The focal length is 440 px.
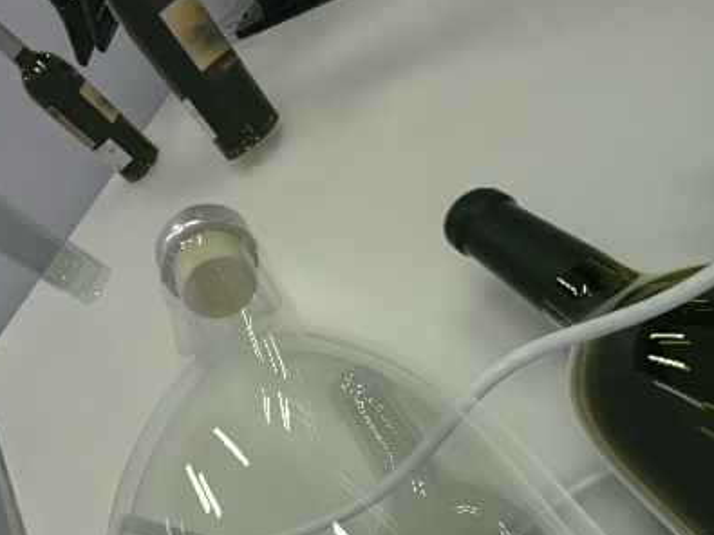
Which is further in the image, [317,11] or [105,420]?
[317,11]

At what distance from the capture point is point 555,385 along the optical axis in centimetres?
22.4

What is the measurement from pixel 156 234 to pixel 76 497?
12.59 inches

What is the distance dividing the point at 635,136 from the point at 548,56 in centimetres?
10.1

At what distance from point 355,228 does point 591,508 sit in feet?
0.72

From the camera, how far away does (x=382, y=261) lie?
1.037ft

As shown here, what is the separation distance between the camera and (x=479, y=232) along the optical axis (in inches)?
8.40

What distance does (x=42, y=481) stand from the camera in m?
0.35

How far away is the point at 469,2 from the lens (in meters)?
0.45

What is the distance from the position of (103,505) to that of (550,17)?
49.2cm

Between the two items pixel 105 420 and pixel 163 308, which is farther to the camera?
pixel 163 308

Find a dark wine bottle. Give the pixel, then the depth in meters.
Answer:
[172, 2], 0.399 meters

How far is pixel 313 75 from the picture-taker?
1.753 feet

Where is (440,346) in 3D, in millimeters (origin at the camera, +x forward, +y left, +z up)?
(260, -39, -45)

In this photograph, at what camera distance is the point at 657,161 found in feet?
0.89

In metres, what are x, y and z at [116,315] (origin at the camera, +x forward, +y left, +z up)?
(0.461, 0.284, -0.056)

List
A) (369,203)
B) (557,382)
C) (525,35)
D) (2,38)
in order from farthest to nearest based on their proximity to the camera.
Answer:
(2,38)
(525,35)
(369,203)
(557,382)

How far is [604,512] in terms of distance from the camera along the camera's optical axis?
0.19 meters
